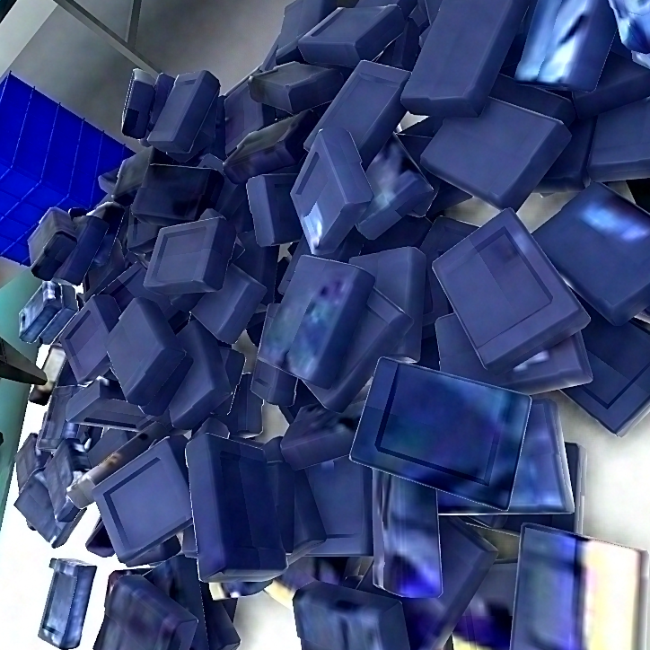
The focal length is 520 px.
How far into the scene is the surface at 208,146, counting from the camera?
31.8cm
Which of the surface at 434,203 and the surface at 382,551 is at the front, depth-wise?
The surface at 382,551
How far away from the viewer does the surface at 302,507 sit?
20.6cm
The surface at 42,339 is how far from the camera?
45.0cm
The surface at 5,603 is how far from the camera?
39.7cm
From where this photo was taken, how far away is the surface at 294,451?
20.7cm
